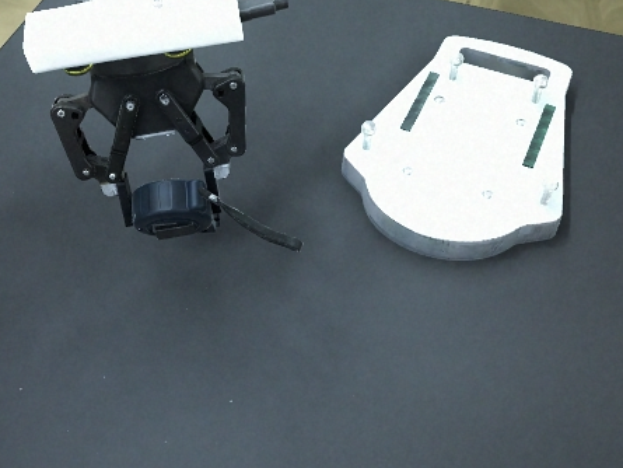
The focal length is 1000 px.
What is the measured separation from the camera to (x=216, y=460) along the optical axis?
2.216ft

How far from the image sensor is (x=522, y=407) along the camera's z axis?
2.372 ft

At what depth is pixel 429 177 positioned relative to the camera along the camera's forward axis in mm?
853

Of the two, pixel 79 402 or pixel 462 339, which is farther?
pixel 462 339

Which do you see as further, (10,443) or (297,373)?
(297,373)

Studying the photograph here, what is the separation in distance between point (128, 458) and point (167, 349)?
0.096 m

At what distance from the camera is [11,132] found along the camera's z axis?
2.937 ft

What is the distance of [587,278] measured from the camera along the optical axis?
2.673ft

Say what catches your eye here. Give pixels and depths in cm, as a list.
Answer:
- thick white plate (459, 131): 89.8 cm
- blue measuring tape (177, 216): 73.4 cm

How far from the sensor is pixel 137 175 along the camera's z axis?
86.6 centimetres

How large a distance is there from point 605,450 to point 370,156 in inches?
12.33

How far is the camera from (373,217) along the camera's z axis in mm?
838

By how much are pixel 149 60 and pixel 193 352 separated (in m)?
0.215

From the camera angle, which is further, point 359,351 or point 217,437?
point 359,351

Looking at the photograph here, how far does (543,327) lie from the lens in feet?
2.547

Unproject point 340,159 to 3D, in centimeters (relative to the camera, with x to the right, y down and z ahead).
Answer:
(2.6, -6.7, 89.7)

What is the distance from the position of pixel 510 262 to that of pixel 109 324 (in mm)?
324

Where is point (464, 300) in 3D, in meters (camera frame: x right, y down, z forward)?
(0.119, 0.052, 0.790)
